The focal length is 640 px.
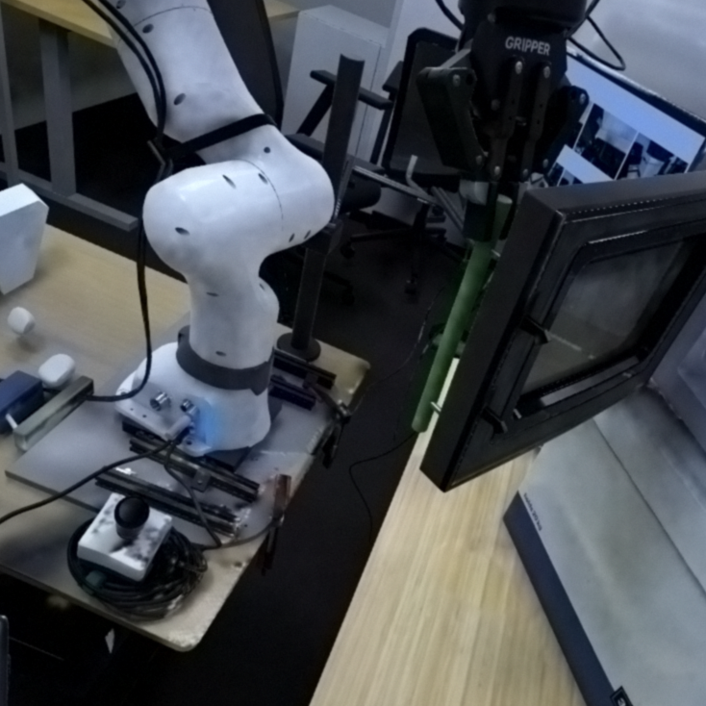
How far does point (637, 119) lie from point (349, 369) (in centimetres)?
95.3

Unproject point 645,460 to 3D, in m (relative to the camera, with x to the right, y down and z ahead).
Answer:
(0.319, 0.116, 0.658)

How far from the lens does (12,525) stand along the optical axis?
2.659 ft

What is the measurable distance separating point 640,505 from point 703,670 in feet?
0.591

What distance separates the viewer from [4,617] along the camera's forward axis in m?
0.300

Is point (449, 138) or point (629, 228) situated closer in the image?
point (449, 138)

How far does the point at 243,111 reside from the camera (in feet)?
2.509

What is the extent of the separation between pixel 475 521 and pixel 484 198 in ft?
2.042

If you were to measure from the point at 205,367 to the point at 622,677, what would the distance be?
644 mm

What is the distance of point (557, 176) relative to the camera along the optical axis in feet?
5.899

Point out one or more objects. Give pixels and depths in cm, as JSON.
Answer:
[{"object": "white box", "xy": [121, 524], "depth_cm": 69.1}, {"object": "dark blue box", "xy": [23, 385], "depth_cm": 94.9}]

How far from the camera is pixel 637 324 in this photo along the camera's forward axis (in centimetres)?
63.3

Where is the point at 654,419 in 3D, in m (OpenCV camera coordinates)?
(0.341, 0.075, 0.688)

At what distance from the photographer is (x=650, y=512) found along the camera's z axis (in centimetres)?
64.9

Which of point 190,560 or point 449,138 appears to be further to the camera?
point 190,560

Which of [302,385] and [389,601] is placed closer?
[389,601]

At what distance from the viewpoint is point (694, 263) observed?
2.011 ft

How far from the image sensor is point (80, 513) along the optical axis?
2.774 ft
